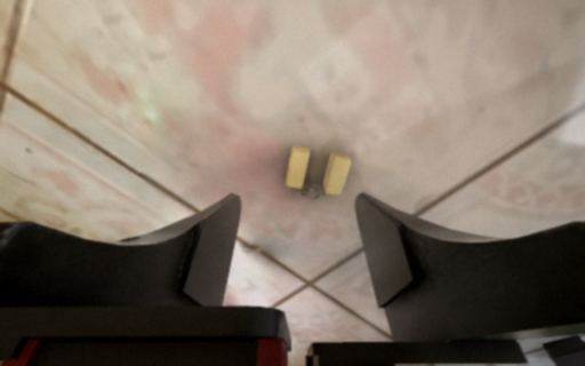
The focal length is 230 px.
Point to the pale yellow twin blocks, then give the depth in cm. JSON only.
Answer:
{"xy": [293, 180], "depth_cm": 17.0}

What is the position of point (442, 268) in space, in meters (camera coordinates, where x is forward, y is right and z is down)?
(0.066, 0.044, 0.025)

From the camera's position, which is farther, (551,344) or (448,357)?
(551,344)

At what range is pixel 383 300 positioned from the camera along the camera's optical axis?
0.11 m

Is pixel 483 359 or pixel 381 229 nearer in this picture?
pixel 483 359

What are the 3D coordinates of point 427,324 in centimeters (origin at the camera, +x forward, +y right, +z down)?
(7.6, 4.5, 4.7)

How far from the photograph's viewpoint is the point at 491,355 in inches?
2.51

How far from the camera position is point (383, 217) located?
101 mm

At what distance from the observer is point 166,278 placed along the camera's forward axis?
0.236ft

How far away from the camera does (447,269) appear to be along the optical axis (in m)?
0.06

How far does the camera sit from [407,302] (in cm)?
8.9

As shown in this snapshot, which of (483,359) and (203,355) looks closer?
(203,355)

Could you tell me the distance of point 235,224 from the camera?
139 millimetres

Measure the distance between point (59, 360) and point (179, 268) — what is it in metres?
0.06

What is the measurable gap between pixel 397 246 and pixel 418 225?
12 millimetres

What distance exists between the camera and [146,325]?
2.6 centimetres

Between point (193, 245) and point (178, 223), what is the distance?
12 mm

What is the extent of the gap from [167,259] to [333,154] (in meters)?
0.13
